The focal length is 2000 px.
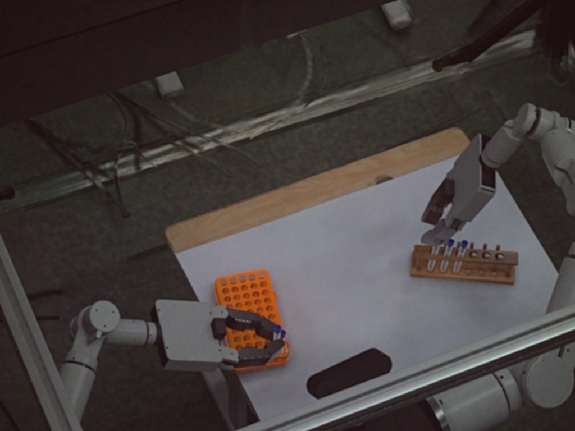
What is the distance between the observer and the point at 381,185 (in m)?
4.75

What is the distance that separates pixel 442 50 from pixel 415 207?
3.865ft

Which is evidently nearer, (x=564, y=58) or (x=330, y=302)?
(x=330, y=302)

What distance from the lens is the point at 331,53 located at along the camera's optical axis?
5769 millimetres

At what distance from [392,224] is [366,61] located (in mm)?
1171

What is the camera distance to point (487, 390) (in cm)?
381.8

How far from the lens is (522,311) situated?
4.55 metres

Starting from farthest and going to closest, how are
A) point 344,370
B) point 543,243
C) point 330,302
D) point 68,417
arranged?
point 543,243 > point 330,302 > point 344,370 > point 68,417

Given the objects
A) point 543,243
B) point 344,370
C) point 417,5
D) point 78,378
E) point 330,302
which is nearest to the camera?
point 344,370

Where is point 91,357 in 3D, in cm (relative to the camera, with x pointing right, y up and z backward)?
(-39.1, -28.5, -399.8)

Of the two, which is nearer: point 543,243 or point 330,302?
point 330,302

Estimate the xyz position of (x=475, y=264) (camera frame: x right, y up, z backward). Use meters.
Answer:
(0.433, -0.112, -4.605)

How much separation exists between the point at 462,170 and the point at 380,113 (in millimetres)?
1351

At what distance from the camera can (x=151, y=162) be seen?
17.987 feet

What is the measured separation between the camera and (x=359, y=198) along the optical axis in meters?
4.72

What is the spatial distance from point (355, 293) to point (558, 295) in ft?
2.70

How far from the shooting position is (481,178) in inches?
165.70

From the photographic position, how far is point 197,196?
5.45m

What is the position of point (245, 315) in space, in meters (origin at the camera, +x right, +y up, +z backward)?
(-0.091, -0.213, -4.278)

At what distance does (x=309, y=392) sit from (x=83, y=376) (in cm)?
59.8

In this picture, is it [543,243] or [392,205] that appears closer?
[392,205]

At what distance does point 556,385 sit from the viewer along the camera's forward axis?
3839mm

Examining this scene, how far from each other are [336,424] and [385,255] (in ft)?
6.04
